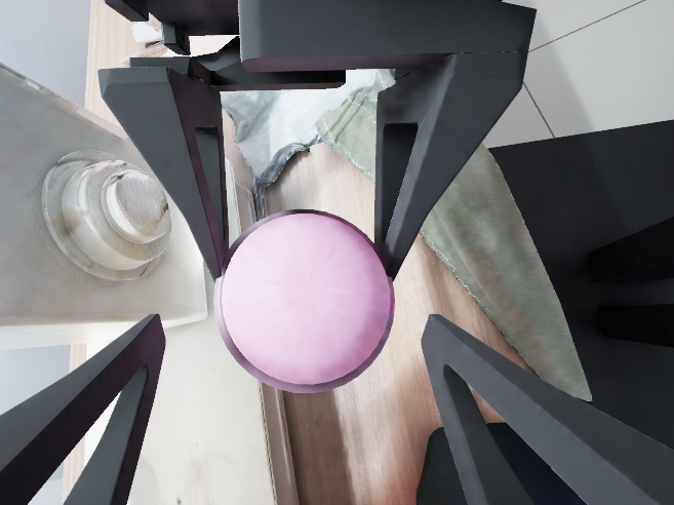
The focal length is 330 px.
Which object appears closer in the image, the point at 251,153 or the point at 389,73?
the point at 389,73

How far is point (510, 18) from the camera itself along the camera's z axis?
83 millimetres

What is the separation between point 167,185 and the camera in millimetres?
90

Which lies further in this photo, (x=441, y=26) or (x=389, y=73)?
(x=389, y=73)

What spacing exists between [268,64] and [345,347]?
8.2cm

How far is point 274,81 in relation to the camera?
0.118 m

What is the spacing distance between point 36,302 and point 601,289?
79.3 centimetres

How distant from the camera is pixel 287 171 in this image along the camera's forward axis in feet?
0.999

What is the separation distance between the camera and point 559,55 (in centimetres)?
98.3

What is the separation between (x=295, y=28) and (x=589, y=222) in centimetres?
76.3

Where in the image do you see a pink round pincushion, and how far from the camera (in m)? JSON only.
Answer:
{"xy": [279, 326], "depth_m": 0.096}

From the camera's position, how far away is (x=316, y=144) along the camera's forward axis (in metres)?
0.301

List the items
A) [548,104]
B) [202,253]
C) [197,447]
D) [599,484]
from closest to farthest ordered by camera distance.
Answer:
[599,484]
[202,253]
[197,447]
[548,104]

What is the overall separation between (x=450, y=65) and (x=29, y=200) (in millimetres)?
183

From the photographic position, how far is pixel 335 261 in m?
0.102

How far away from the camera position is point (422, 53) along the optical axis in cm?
8.1

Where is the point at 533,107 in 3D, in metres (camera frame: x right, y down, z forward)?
(0.500, -0.402, 0.980)

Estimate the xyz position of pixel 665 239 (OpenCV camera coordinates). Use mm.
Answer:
(365, -21, 465)
